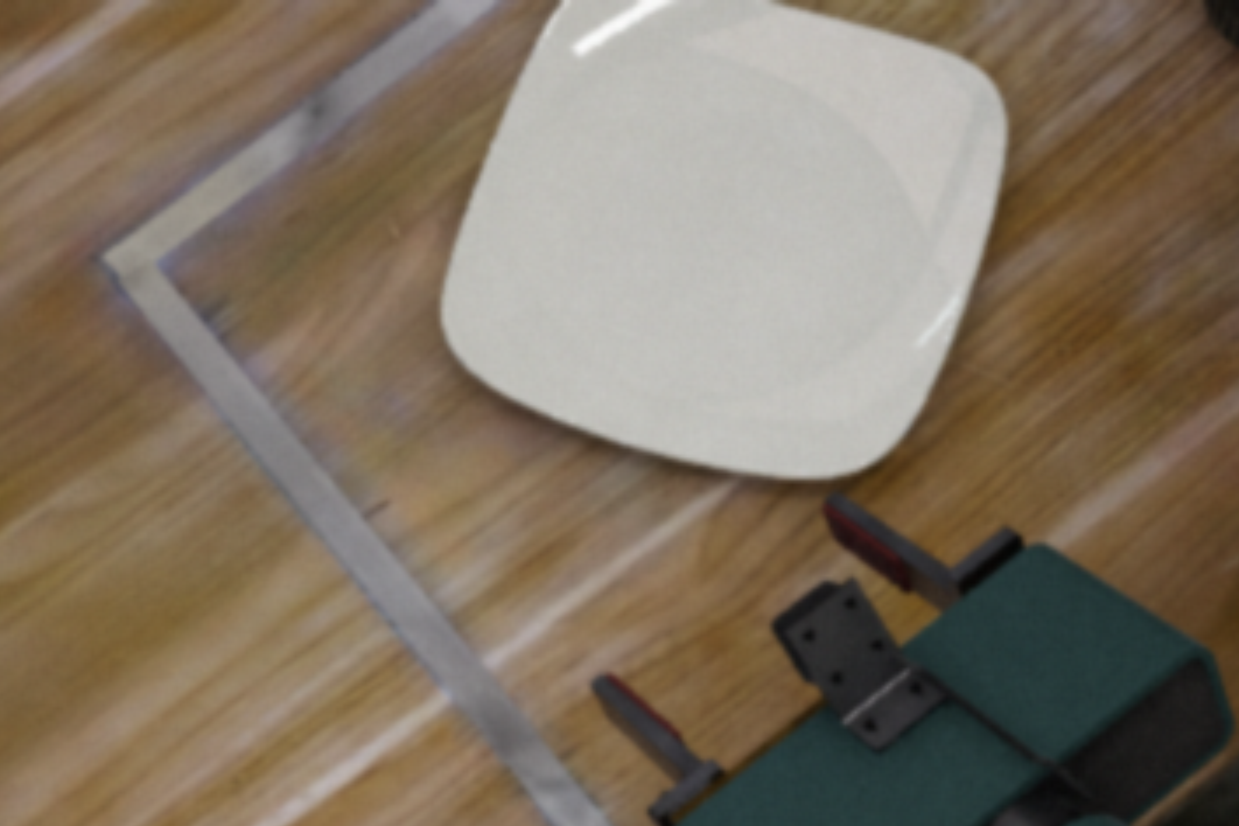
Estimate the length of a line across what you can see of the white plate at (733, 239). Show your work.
Real size: about 21.1 cm
Opposite edges: (487, 157), (965, 301)
Size in pixels = sqrt((965 - 487)^2 + (301 - 157)^2) = 499 px
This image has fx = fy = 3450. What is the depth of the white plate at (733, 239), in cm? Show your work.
Distance = focal length * real size / size in pixels = 3450 * 21.1 / 499 = 145.9 cm
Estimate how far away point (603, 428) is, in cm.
142.1
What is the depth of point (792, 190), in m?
1.457
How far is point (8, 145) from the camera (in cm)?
150.8
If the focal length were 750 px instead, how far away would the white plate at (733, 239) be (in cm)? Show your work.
Distance = focal length * real size / size in pixels = 750 * 21.1 / 499 = 31.7 cm
